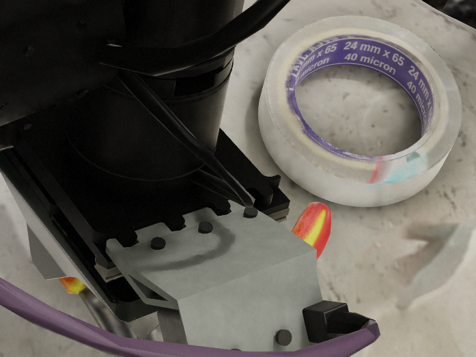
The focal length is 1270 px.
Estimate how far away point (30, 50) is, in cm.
35.6
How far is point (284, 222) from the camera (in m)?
0.63
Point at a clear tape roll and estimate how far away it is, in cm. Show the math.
Location: (347, 177)
Edges: (268, 66), (447, 155)
Apparent span = √((447 − 268)² + (155 − 66)²) = 200 px
Actual span ≈ 10.1 cm
Distance from the camera = focal length × actual span ÷ apparent span = 1270 × 10.1 ÷ 200 = 64.1 cm
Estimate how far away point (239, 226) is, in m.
0.46
